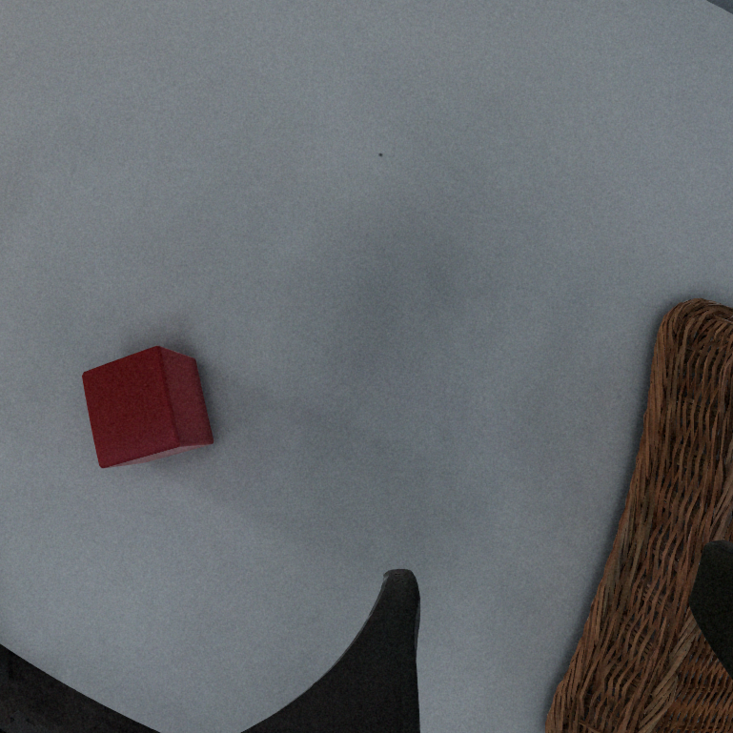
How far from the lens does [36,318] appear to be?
0.287 meters

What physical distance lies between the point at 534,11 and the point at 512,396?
0.923 ft

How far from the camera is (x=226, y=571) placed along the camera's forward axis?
26.2 cm

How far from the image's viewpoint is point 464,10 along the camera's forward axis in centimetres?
29.6

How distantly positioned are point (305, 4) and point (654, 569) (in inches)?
16.76

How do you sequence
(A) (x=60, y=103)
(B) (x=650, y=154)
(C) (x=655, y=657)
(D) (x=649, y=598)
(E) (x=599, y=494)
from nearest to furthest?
(C) (x=655, y=657) → (D) (x=649, y=598) → (E) (x=599, y=494) → (B) (x=650, y=154) → (A) (x=60, y=103)

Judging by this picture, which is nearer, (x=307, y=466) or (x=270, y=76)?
(x=307, y=466)

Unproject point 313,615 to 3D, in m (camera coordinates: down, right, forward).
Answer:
(0.137, -0.031, 0.256)

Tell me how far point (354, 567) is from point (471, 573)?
0.210 ft

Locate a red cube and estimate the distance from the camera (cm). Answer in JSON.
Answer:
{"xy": [118, 393], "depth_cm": 22.7}

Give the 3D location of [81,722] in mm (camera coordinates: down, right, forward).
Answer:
(931, -776, 964)

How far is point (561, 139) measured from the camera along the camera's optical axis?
11.03 inches

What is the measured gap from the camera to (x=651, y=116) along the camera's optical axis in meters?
0.279

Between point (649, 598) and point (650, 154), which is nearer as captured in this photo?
point (649, 598)

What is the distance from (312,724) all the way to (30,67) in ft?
1.625

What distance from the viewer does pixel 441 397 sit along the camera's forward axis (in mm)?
266

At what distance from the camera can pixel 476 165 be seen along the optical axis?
281 millimetres

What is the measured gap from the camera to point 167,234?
28.7 cm
